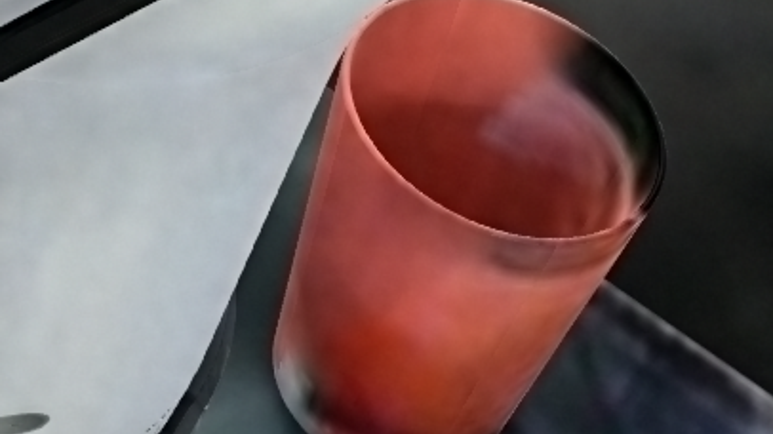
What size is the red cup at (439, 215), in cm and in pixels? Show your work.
True size ~ 12.4 cm
Opposite edges: (300, 424), (569, 21)
Size in the image = sqrt((569 - 300)**2 + (424 - 21)**2) = 485 px
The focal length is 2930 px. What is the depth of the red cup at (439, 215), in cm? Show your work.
Distance = focal length * true size / size in the image = 2930 * 12.4 / 485 = 74.9 cm
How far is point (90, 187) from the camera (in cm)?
39.5
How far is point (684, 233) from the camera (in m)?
2.003
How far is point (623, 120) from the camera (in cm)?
74.3
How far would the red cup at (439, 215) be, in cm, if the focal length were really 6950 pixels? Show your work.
Distance = focal length * true size / size in the image = 6950 * 12.4 / 485 = 177.7 cm
